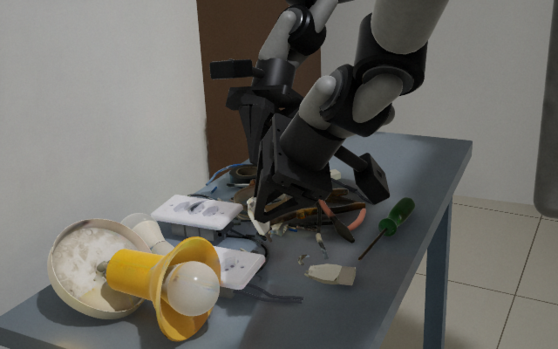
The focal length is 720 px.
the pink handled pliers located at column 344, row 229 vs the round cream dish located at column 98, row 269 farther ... The pink handled pliers
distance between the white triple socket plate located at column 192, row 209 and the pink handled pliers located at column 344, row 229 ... 223 mm
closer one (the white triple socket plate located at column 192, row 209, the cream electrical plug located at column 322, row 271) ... The cream electrical plug
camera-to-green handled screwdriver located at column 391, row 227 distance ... 1013 mm
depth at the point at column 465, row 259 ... 2369 mm
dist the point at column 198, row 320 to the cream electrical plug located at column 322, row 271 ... 172 mm
